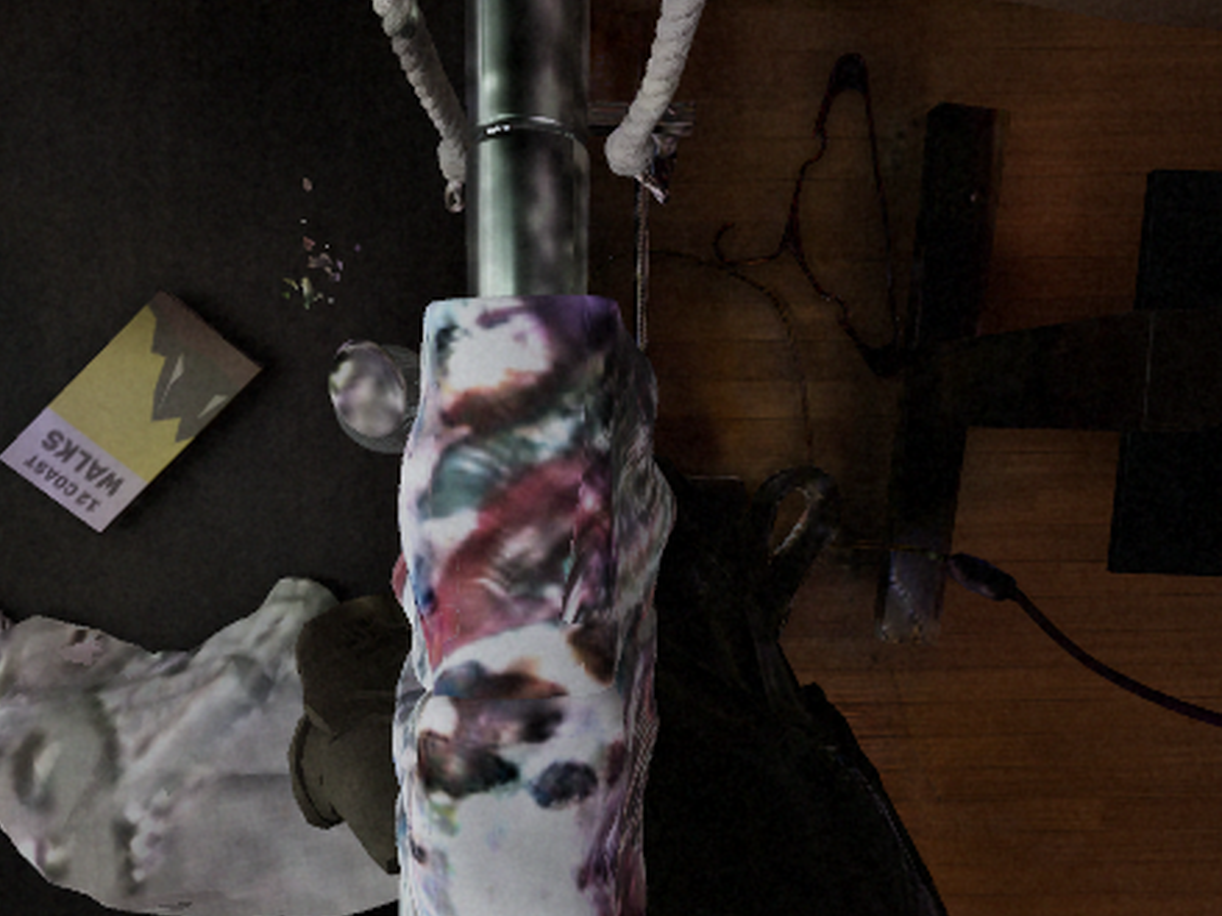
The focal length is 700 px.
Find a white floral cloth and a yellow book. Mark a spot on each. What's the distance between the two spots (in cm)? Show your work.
White floral cloth: pixel (535, 822), depth: about 12.5 cm
Yellow book: pixel (98, 471), depth: about 51.3 cm
Gap in the image plane: about 33.5 cm
Depth gap = 51.3 - 12.5 = 38.8 cm
Total distance = sqrt(gap in the image plane^2 + depth gap^2) = sqrt(33.5^2 + 38.8^2) = 51.3 cm
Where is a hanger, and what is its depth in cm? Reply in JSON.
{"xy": [844, 76], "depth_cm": 91.1}
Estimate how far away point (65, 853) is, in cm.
48.3
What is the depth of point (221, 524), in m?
0.54
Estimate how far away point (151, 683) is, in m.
0.52
